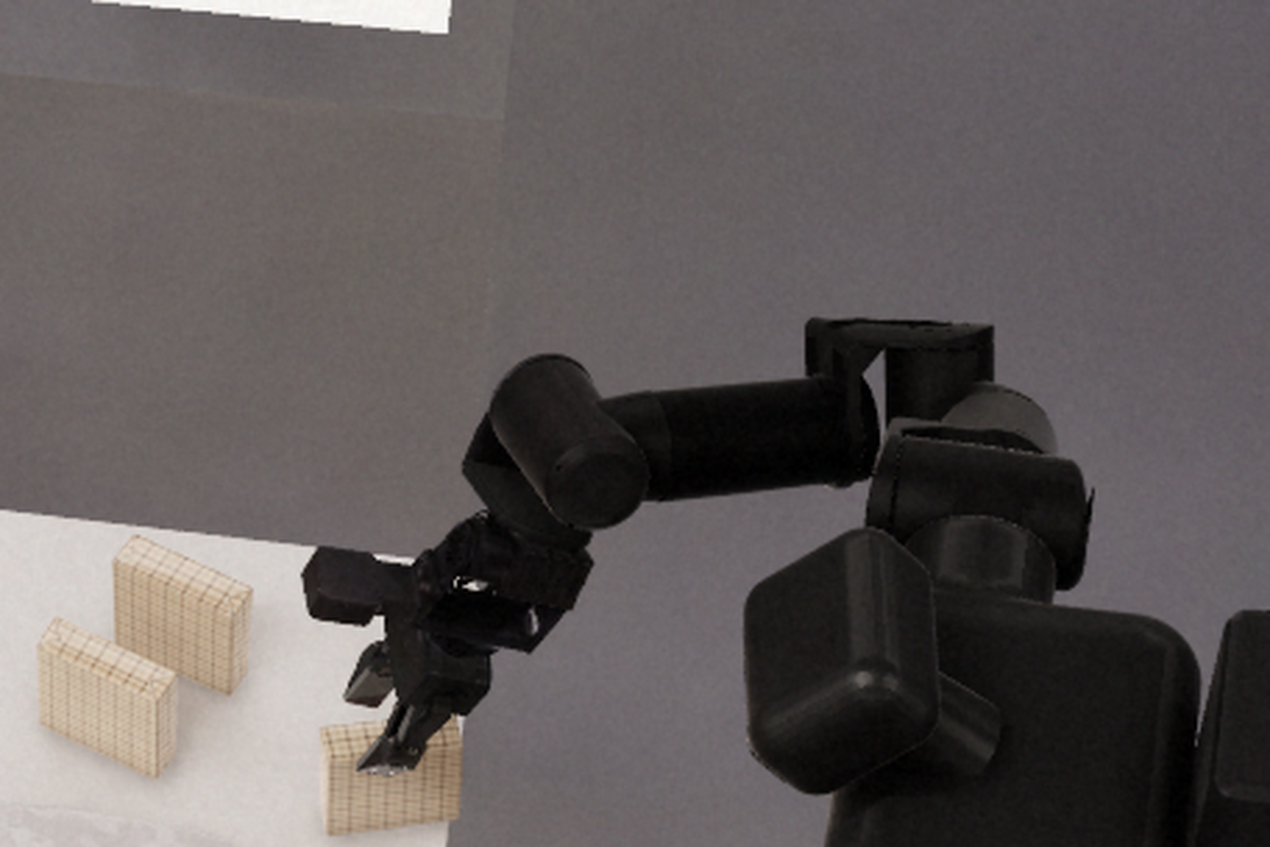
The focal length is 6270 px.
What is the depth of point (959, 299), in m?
5.91
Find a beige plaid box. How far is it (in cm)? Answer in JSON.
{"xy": [98, 714], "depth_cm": 455.6}
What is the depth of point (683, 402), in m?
4.31
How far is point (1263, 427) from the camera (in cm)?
583.7
